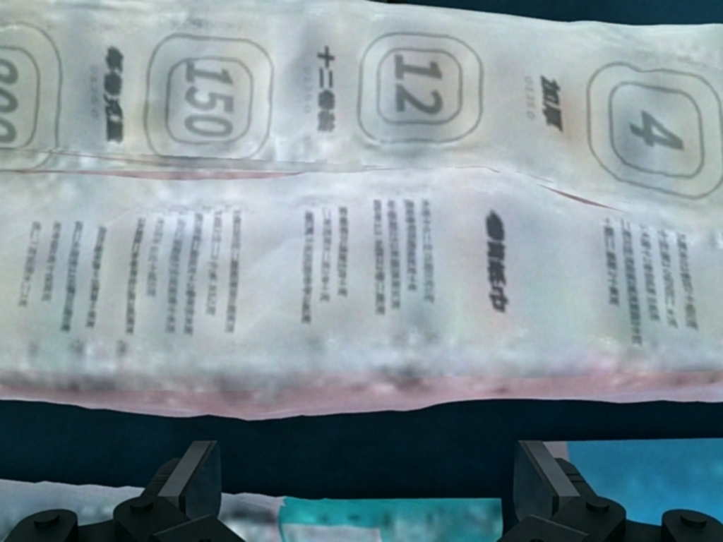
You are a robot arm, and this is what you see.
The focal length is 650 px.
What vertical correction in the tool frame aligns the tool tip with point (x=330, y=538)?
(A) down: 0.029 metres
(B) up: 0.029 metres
A
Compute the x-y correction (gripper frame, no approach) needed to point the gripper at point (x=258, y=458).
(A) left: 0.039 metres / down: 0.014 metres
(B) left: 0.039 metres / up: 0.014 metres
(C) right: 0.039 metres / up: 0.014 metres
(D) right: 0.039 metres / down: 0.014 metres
A
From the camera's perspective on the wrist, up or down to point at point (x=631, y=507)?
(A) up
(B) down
B
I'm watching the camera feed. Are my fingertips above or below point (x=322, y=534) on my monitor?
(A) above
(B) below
A
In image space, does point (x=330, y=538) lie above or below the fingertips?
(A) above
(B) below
B
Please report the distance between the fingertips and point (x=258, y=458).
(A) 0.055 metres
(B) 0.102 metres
A
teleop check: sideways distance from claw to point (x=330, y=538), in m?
Left: 0.012 metres
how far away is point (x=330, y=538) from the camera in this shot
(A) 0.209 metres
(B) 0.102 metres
A
